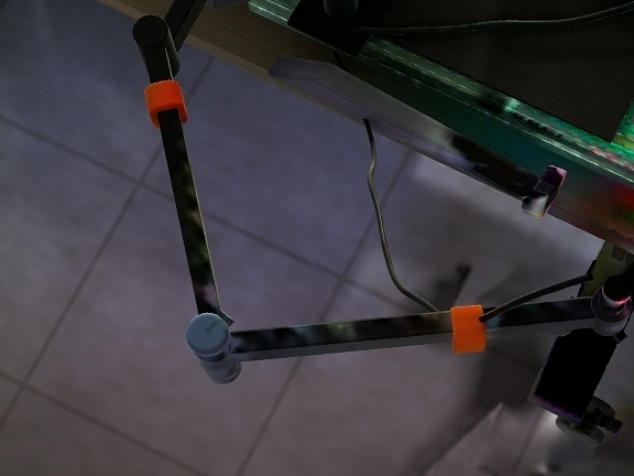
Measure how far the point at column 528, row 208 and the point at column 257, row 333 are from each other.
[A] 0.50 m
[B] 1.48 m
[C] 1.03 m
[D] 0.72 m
[A] 0.50 m

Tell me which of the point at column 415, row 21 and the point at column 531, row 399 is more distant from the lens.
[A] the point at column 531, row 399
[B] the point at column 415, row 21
[A] the point at column 531, row 399

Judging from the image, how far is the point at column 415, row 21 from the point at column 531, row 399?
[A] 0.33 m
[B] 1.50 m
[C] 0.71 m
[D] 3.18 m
[C] 0.71 m

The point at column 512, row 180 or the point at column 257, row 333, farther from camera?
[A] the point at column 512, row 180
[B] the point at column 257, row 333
[A] the point at column 512, row 180

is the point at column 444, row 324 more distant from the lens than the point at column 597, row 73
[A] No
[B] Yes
[A] No

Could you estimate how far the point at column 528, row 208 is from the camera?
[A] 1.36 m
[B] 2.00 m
[A] 1.36 m

